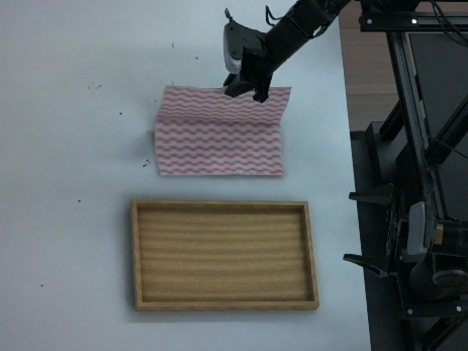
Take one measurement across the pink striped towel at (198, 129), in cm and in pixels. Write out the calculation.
Physical size ≈ 23.3 cm
Edge pixels: (154, 129), (279, 129)
Size in the image = 279 - 154 = 125 px
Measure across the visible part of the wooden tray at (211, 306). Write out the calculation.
Physical size ≈ 30.2 cm
Edge pixels: (142, 306), (314, 306)
Size in the image = 314 - 142 = 172 px
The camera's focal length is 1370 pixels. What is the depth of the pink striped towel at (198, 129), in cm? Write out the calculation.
Distance from the camera = focal length · physical size / size in the image = 1370 · 23.3 / 125 = 255.4 cm
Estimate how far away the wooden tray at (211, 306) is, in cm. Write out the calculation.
Distance from the camera = focal length · physical size / size in the image = 1370 · 30.2 / 172 = 240.5 cm
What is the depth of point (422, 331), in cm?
300.5
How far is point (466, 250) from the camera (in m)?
2.27
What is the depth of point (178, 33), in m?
2.59
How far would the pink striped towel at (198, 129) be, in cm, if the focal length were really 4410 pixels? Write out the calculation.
Distance from the camera = focal length · physical size / size in the image = 4410 · 23.3 / 125 = 822.0 cm
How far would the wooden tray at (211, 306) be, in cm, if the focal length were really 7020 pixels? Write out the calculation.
Distance from the camera = focal length · physical size / size in the image = 7020 · 30.2 / 172 = 1232.6 cm
